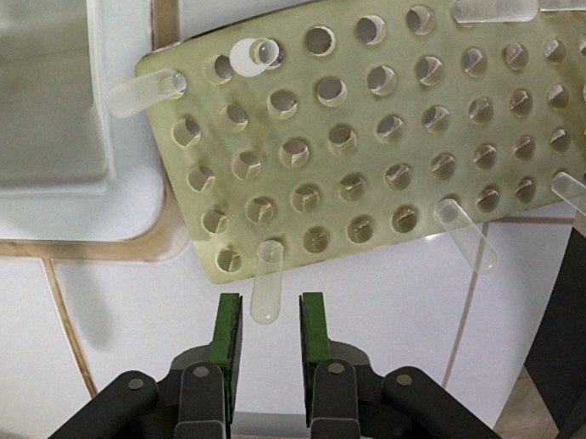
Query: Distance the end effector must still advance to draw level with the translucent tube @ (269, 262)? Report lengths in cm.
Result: Approx. 2.4 centimeters.
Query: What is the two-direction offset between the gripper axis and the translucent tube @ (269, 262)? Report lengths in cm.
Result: Left by 0.1 centimeters; up by 1.1 centimeters.
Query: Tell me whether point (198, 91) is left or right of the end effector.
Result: Left.
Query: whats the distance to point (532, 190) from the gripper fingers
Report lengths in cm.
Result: Approx. 14.0 centimeters.
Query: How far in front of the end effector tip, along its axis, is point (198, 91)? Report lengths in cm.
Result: Approx. 4.4 centimeters.
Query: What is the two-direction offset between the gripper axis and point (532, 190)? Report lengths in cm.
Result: Right by 12.8 centimeters; up by 3.8 centimeters.
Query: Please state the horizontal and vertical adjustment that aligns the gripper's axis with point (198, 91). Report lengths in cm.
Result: Left by 2.9 centimeters; up by 7.9 centimeters.
